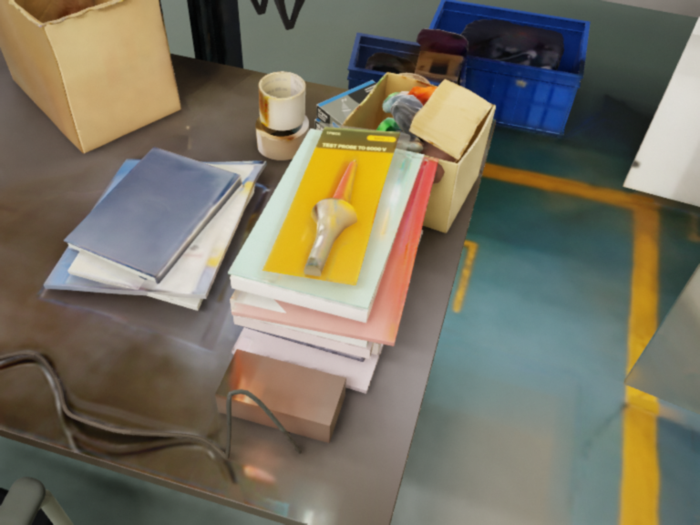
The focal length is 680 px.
How far is it from the tape roll at (283, 106) over to the navy blue notebook at (159, 238)? Use centimetres. Spell it out. Thirty-four centimetres
How far is it from the loose papers at (113, 275) over to the red folder at (375, 326)? Use centimetres. Spell it out. Forty-three centimetres
How far is it from the tan cardboard box at (453, 118) over to the point at (685, 263)? Use centimetres. Spell it out. One hundred forty-five centimetres
How far is it from the point at (618, 187) over to the point at (453, 392)? Use centimetres. Spell it out. One hundred ten centimetres
